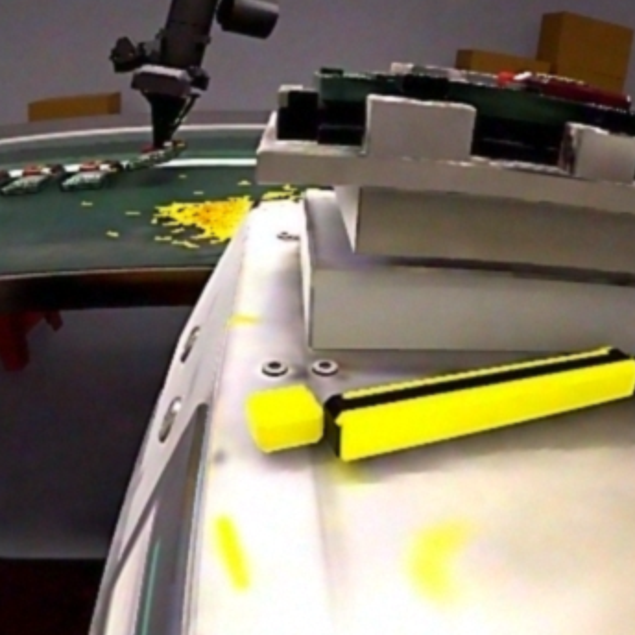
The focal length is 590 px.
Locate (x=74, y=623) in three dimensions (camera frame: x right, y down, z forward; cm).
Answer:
(-26.2, 29.7, 52.1)

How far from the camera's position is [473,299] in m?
0.194

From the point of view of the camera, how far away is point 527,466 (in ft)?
0.475

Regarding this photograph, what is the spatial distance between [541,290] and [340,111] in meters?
0.090

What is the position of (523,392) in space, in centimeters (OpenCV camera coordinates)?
(5.6, 2.0, 15.5)

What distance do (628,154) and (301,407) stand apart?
4.74 inches

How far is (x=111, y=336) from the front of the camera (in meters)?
2.122

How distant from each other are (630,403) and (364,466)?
97 millimetres

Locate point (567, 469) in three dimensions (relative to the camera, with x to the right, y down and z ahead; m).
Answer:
(0.066, 0.040, 0.143)

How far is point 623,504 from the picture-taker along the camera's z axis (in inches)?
5.10

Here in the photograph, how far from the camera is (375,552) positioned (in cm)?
11.8

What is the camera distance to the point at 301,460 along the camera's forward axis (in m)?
0.146

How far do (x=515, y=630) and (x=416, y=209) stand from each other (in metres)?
0.118

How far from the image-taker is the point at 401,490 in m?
0.136

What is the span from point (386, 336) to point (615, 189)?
8.8 cm

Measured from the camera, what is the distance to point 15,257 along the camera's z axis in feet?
1.463

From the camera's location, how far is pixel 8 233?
51.0cm
